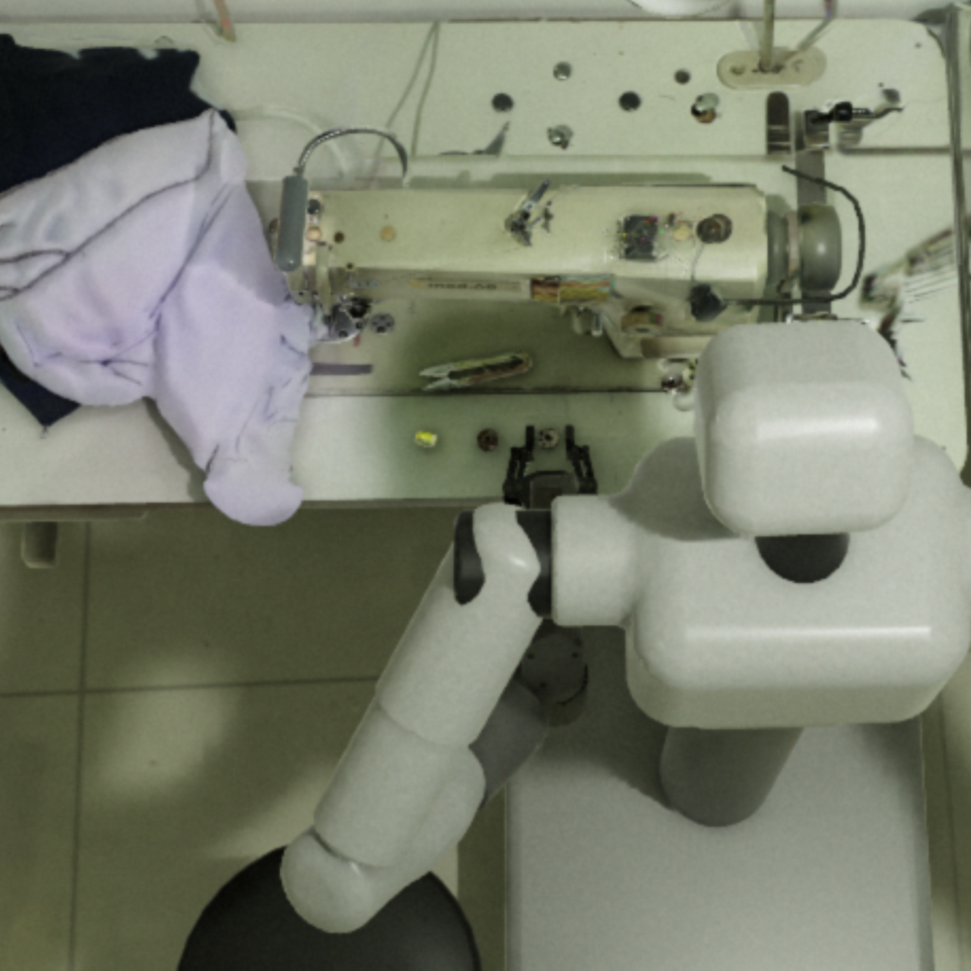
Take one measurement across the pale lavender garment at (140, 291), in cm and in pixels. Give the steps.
Actual size ≈ 39.0 cm
Edges: (82, 157), (239, 521)
Size in the image = √((239 - 82)² + (521 - 157)²) = 396 px
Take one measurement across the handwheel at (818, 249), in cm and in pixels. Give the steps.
Actual size ≈ 8.3 cm
Edges: (817, 203), (820, 292)
Size in the image = √((820 - 817)² + (292 - 203)²) = 89 px
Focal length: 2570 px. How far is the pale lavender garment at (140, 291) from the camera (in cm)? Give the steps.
Distance = focal length × actual size / size in the image = 2570 × 39.0 / 396 = 253.1 cm
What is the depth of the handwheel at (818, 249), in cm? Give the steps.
Distance = focal length × actual size / size in the image = 2570 × 8.3 / 89 = 239.7 cm
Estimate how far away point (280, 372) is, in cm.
250.4
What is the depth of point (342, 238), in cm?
235.4
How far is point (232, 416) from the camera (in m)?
2.456
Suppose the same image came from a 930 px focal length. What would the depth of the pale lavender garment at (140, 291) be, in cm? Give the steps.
Distance = focal length × actual size / size in the image = 930 × 39.0 / 396 = 91.6 cm
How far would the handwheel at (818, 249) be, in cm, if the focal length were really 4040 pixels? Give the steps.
Distance = focal length × actual size / size in the image = 4040 × 8.3 / 89 = 376.8 cm
